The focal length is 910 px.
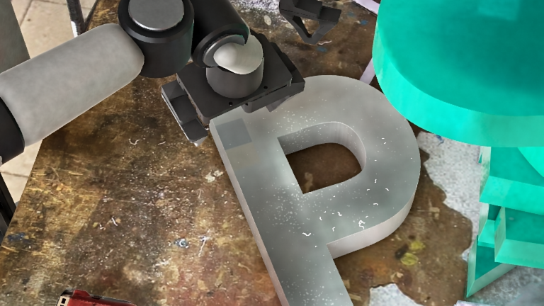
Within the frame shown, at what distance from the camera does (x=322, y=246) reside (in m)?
1.091

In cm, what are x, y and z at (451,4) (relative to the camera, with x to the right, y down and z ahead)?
(16.5, -13.6, 83.5)

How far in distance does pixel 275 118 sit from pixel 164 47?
44.9 centimetres

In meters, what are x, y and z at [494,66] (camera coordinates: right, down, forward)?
(0.194, -0.076, 0.796)

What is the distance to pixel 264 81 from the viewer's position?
3.007ft

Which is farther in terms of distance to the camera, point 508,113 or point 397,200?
point 397,200

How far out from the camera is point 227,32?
31.40 inches

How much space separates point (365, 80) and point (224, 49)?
51.6cm

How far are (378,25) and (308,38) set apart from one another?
0.794 feet

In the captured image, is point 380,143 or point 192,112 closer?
point 192,112

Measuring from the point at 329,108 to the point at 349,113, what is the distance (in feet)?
0.090

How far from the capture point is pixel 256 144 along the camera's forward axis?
1170 mm

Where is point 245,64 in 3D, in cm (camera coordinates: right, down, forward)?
(-2.4, -8.1, 83.3)

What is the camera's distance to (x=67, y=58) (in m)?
0.723

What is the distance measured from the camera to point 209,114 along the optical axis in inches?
35.22

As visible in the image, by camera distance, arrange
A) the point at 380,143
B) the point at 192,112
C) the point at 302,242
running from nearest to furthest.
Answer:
the point at 192,112, the point at 302,242, the point at 380,143

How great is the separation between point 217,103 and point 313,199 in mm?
270

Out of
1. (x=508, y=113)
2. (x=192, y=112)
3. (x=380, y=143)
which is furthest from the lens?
(x=380, y=143)

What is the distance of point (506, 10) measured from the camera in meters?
0.832

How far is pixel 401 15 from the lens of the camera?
0.827 meters

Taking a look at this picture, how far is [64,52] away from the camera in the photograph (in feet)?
2.383

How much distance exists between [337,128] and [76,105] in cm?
53.3
